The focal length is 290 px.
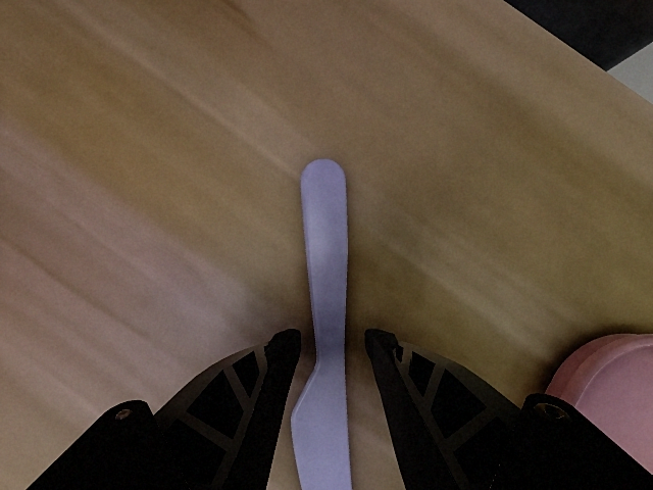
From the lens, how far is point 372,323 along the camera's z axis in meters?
0.12

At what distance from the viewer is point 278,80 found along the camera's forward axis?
0.13 meters

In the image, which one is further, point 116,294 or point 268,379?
point 116,294

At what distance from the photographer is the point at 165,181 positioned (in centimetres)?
12.6

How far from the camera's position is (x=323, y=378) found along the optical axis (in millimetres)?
121

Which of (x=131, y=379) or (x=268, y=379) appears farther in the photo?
(x=131, y=379)

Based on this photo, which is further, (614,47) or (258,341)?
(614,47)

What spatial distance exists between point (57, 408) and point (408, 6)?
234 mm

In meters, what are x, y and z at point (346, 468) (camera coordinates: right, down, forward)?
(0.008, 0.094, 0.120)

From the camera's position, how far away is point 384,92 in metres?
0.13

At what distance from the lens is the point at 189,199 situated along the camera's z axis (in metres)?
0.13

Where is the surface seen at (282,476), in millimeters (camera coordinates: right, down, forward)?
(-19, 99, 123)

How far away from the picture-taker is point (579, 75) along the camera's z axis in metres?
0.13

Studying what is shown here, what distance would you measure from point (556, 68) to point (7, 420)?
0.29 metres

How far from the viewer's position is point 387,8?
0.423ft

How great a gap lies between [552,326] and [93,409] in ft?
0.67

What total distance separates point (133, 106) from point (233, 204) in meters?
0.06
